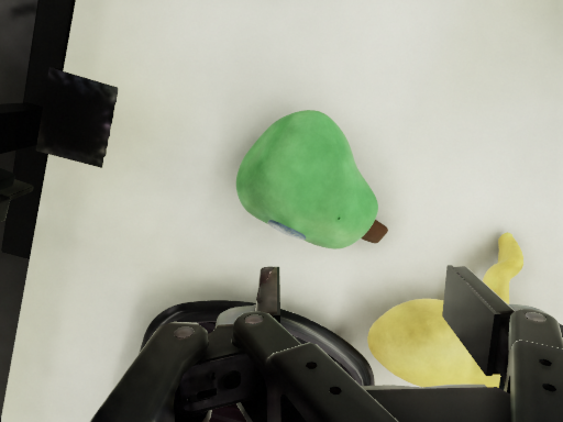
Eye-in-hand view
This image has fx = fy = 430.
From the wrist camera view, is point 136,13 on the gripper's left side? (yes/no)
Yes.
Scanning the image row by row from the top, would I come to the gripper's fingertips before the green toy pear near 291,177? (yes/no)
No.
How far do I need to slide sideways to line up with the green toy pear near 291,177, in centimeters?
About 2.5 centimeters left.
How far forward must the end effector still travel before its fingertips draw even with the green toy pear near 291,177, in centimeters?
Roughly 5.3 centimeters.
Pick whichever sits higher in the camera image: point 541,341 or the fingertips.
The fingertips are higher in the camera image.
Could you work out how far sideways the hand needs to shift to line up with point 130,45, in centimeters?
Maybe 11.7 centimeters left.
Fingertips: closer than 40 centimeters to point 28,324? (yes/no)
Yes.
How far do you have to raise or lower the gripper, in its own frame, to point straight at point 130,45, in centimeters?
Go 9.8 centimeters up.
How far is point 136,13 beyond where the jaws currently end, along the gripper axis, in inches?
Something like 4.5 inches.
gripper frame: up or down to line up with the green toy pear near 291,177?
Move the gripper up.
